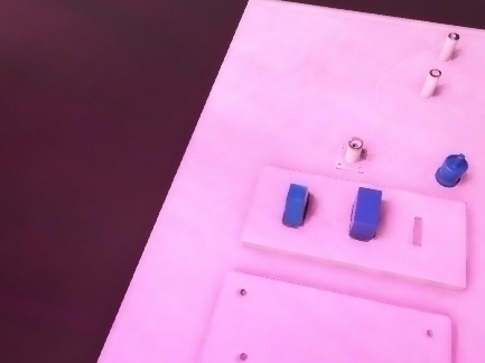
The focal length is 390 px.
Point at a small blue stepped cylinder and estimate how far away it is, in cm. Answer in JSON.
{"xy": [446, 178], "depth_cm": 22.4}
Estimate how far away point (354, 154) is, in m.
0.225
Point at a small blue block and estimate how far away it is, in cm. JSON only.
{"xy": [290, 215], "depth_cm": 20.1}
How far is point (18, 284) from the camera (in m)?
0.207
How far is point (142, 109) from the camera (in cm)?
26.4
